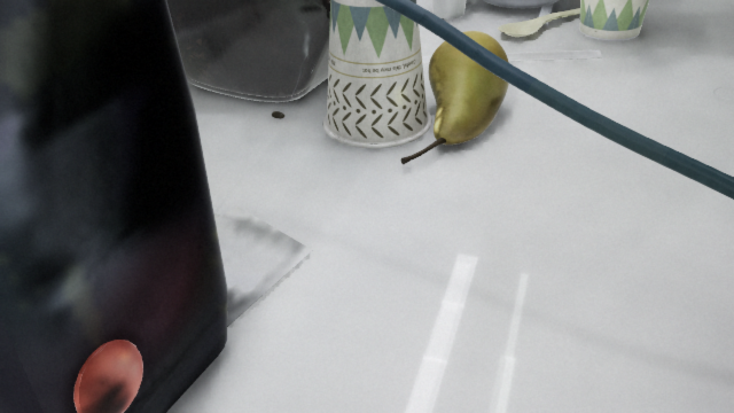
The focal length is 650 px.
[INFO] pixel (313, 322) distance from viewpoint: 0.342 m
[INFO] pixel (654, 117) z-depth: 0.516 m
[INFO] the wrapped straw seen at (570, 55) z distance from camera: 0.626 m
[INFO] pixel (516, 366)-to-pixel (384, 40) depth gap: 0.144 m
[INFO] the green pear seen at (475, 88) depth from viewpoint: 0.490 m
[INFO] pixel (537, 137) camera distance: 0.498 m
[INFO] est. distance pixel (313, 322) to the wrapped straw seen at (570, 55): 0.418 m
